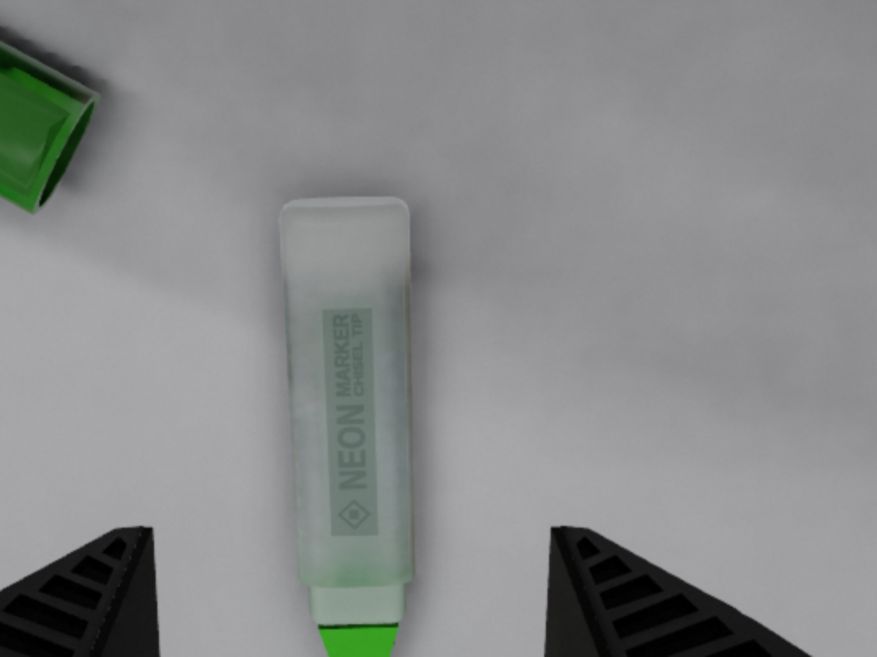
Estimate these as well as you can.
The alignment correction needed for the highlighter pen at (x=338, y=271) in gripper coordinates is 0.3 cm left and 2.5 cm up.
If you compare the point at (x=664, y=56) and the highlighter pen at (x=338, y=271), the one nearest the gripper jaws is the highlighter pen at (x=338, y=271).
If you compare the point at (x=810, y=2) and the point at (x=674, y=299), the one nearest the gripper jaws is the point at (x=674, y=299).
